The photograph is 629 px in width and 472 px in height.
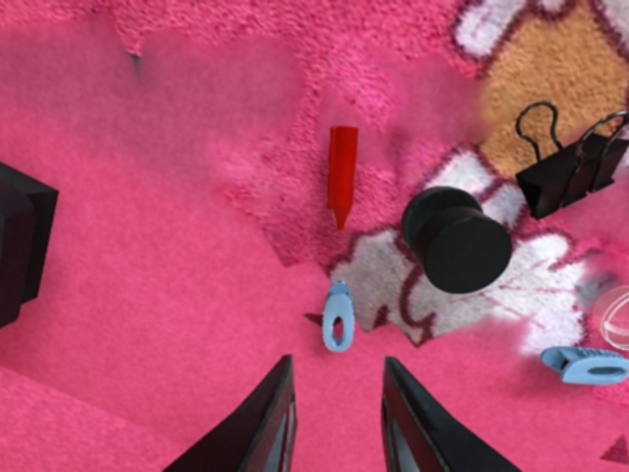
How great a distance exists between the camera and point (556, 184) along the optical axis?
0.09 metres

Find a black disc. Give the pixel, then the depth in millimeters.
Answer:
(469, 244), 88 millimeters

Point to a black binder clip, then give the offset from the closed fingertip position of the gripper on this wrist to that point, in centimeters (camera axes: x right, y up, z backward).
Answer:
(548,182), offset (7.3, 6.7, 0.7)

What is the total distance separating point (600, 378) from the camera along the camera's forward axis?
110mm

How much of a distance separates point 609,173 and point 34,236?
0.24 metres

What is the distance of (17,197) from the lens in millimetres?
107

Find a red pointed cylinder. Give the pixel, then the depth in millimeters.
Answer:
[345, 164], 98 millimeters

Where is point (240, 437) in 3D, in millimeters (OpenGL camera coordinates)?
(-14, -40, -53)

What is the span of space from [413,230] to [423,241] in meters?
0.02

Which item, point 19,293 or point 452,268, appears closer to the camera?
point 452,268

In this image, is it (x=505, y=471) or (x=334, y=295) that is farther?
(x=334, y=295)

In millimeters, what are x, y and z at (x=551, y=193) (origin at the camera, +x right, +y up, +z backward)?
(87, 16, -90)

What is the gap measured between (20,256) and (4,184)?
1.14 inches

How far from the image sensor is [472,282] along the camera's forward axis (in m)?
0.09

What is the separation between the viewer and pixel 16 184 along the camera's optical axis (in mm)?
118

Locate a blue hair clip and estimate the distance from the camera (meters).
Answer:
[340, 290], 0.121 meters

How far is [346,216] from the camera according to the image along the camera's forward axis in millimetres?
106

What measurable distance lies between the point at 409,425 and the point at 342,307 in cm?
5.6

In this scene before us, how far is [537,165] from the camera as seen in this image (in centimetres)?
9.4

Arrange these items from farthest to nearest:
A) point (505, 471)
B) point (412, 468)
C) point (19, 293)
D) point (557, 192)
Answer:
point (19, 293) > point (557, 192) > point (412, 468) > point (505, 471)

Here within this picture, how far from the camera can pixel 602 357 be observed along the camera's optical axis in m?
0.11
